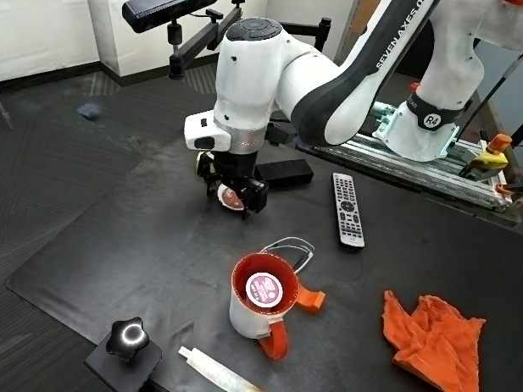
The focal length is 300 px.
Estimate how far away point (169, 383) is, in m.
0.405
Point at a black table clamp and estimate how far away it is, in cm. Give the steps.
Position in the image: (111, 361)
Edges: (108, 388), (149, 337)
Size in the image = √((149 - 108)² + (388 - 337)²) = 65 px
Actual size ≈ 7.9 cm
Depth = focal length × actual size / size in the image = 300 × 7.9 / 65 = 36.5 cm
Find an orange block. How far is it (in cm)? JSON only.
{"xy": [311, 300], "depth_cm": 49.0}
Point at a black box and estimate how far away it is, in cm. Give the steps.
Position in the image: (293, 170)
Edges: (255, 177), (311, 170)
Size in the image = √((311 - 255)² + (177 - 170)²) = 56 px
Actual size ≈ 13.2 cm
Depth = focal length × actual size / size in the image = 300 × 13.2 / 56 = 70.7 cm
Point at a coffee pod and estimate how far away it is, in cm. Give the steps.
Position in the image: (265, 293)
Edges: (246, 292), (282, 292)
Size in the image = 282 - 246 = 36 px
Actual size ≈ 4.9 cm
Depth = focal length × actual size / size in the image = 300 × 4.9 / 36 = 40.8 cm
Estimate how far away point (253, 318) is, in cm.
39.1
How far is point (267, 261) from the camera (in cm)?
43.9
